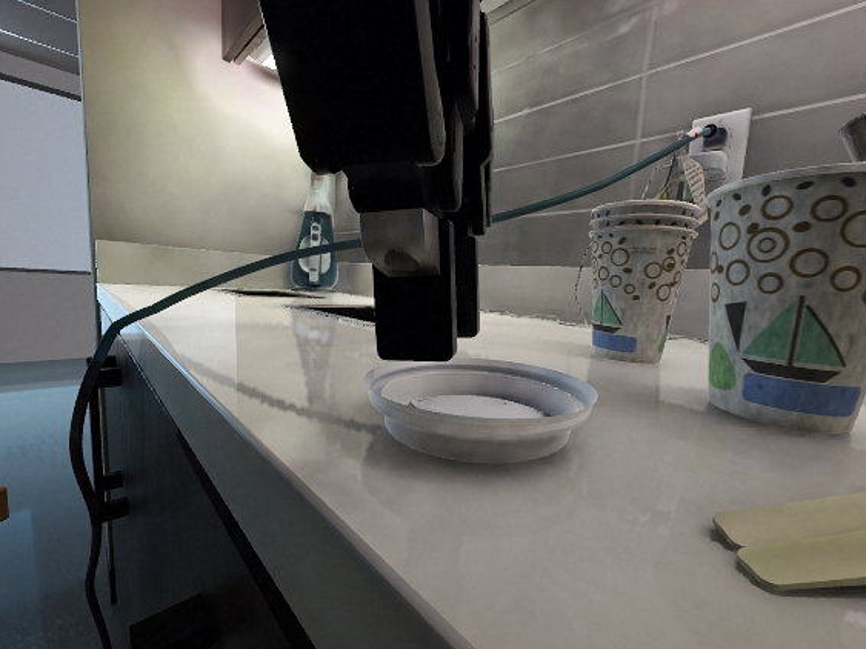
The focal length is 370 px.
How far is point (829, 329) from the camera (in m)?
0.16
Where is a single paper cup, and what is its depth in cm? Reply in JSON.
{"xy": [826, 240], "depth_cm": 15.6}
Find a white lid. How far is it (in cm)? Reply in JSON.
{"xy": [536, 397], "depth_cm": 18.1}
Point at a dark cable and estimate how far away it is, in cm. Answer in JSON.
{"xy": [94, 369], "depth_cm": 33.7}
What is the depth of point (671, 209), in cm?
29.5
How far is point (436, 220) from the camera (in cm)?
9.3
